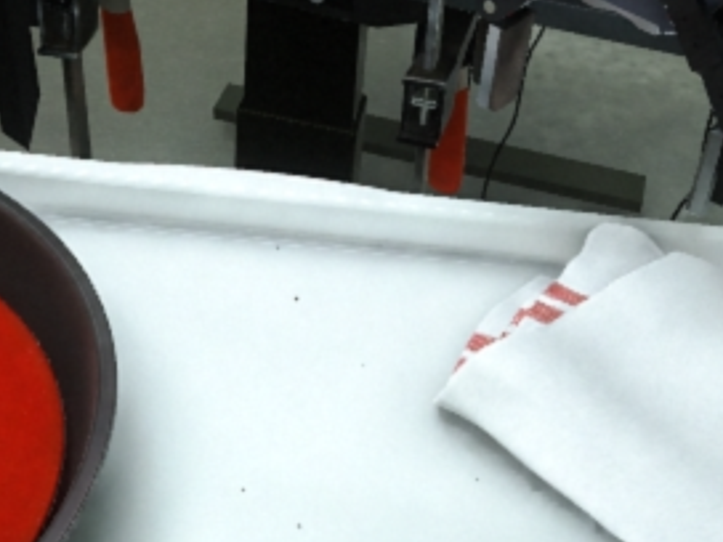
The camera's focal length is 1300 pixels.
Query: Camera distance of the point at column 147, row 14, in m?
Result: Estimated at 2.147 meters.
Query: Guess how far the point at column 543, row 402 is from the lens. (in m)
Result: About 0.511 meters.
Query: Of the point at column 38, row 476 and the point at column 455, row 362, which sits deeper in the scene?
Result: That would be the point at column 455, row 362.
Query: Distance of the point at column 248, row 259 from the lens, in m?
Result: I'd say 0.614 meters.
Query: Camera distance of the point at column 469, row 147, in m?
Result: It's about 1.854 meters away.
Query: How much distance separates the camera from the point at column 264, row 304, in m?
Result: Close to 0.592 meters.
